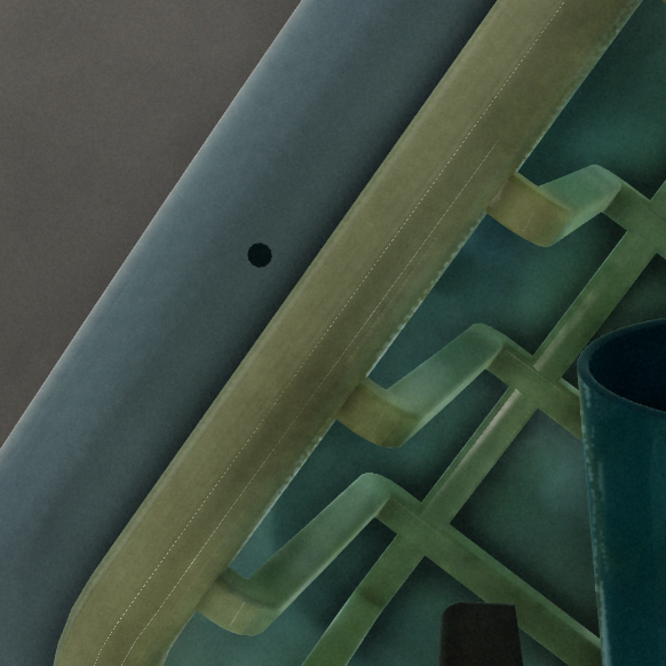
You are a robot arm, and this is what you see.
spatial distance the yellow green dish basket at pixel x=362, y=294 to point x=288, y=364 (cm) ... 1.0
farther item, point x=369, y=547 vs the yellow green dish basket at pixel x=362, y=294 ... point x=369, y=547
point x=288, y=364 observed depth (cm) ... 16.4
